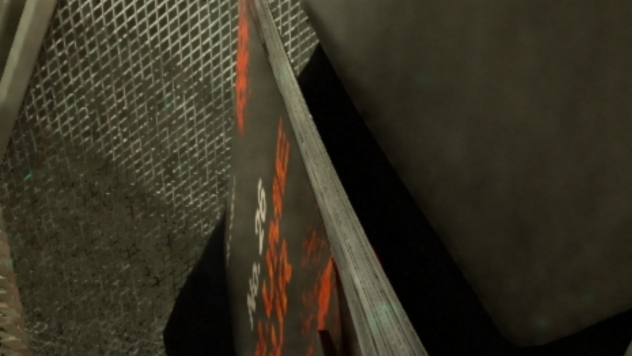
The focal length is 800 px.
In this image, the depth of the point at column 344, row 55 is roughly 29.6 centimeters.
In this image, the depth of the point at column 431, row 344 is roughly 26.4 centimeters.
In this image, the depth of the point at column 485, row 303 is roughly 24.1 centimeters.
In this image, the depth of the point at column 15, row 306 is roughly 21.1 centimeters.
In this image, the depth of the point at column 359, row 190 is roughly 29.6 centimeters.
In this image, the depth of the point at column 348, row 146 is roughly 30.7 centimeters.
